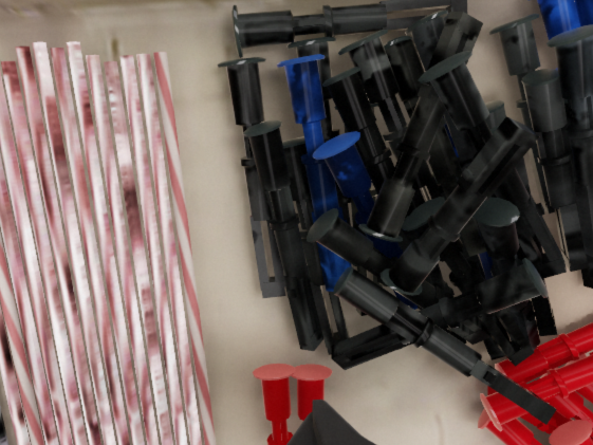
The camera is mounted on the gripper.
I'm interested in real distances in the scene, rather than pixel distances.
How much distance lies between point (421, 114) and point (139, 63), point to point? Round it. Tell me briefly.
Somewhere around 0.06 metres.
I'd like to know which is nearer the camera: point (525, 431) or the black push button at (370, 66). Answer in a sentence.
I'd say the black push button at (370, 66).
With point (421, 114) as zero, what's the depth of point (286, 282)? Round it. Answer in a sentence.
The gap is 0.02 metres.
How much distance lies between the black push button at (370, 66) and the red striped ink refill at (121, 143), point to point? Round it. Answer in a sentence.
It comes to 0.06 metres.
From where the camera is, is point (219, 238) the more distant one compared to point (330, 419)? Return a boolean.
true
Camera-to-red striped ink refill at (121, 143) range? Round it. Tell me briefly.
0.12 metres from the camera.
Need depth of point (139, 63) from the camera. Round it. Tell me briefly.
Maybe 0.12 metres.
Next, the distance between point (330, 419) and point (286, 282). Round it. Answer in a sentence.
My estimate is 0.04 metres.
